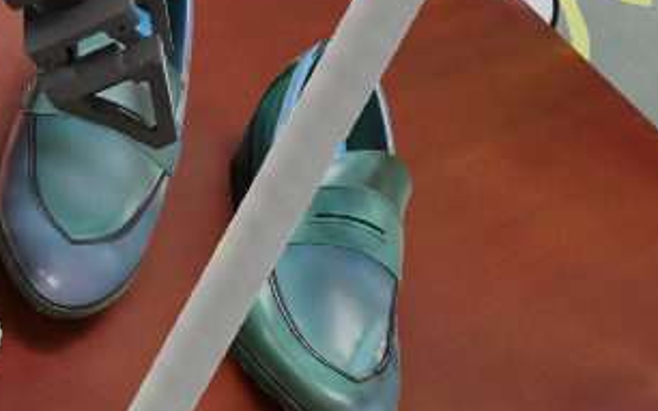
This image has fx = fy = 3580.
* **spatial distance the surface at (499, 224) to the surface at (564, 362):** 0.12 metres.
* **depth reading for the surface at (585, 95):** 2.49 metres.
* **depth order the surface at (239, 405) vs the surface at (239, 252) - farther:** The surface at (239, 405).
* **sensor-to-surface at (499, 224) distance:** 2.33 metres.
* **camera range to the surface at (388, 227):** 2.14 metres.
